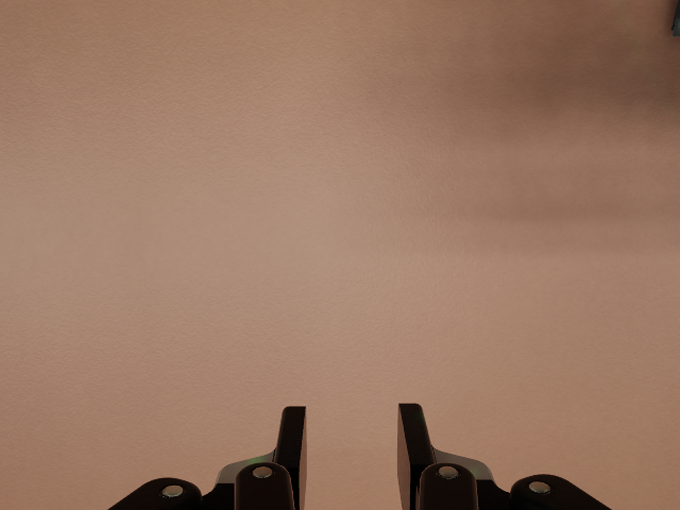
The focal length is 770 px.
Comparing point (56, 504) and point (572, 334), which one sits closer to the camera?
point (572, 334)

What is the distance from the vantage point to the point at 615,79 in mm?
493

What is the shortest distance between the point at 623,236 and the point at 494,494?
1.265 ft

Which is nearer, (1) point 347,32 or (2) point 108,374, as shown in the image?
(1) point 347,32

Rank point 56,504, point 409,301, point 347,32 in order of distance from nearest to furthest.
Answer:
point 347,32 → point 409,301 → point 56,504

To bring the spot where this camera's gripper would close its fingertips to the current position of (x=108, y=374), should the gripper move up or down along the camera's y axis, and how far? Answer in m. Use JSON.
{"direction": "down", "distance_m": 0.035}

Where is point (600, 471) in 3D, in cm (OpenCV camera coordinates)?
(18.6, 15.4, 55.2)

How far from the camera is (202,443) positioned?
0.555m

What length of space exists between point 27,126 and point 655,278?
43.0cm

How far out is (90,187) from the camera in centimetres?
51.6

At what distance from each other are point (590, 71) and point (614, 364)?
200 millimetres

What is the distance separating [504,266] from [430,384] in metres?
0.097

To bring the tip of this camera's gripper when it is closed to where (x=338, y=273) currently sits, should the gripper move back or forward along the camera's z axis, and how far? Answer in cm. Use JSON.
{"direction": "forward", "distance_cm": 31.3}

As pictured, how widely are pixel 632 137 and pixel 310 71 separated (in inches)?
8.37

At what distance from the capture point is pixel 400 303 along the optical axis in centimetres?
52.9

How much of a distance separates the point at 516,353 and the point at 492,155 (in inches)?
5.43

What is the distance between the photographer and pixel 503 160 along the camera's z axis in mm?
506

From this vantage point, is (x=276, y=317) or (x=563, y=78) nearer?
(x=563, y=78)

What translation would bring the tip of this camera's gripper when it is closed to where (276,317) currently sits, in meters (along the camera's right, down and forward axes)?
(-0.047, -0.007, 0.320)

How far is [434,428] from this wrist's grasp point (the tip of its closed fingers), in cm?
34.9

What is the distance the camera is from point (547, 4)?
484 mm

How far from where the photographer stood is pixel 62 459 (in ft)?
1.838

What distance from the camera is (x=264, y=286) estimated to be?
528 millimetres

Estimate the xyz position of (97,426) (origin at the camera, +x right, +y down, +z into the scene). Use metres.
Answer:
(-0.174, 0.123, 0.554)

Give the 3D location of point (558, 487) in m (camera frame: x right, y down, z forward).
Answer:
(0.045, 0.048, 0.160)

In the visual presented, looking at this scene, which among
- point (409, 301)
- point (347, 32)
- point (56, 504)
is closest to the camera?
point (347, 32)

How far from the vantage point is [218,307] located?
532 mm
